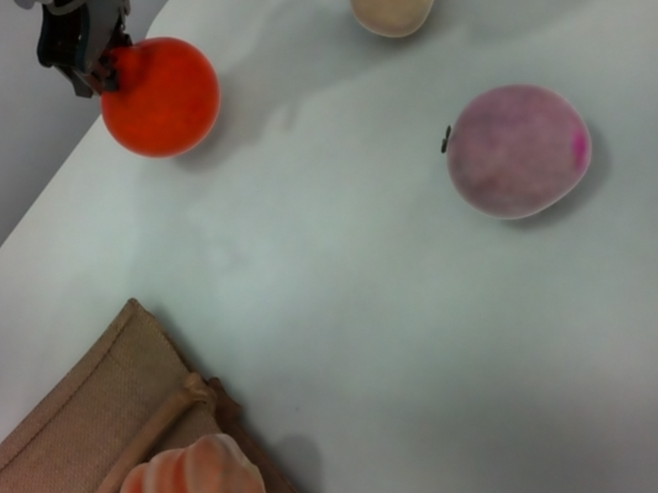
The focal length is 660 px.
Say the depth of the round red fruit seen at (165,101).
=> 419 mm
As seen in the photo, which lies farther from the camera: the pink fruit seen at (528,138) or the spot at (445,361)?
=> the spot at (445,361)
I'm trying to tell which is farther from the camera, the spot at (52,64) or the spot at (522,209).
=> the spot at (52,64)
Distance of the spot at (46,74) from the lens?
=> 564 mm
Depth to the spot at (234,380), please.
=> 392 mm
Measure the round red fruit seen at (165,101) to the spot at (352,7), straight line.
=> 133 mm
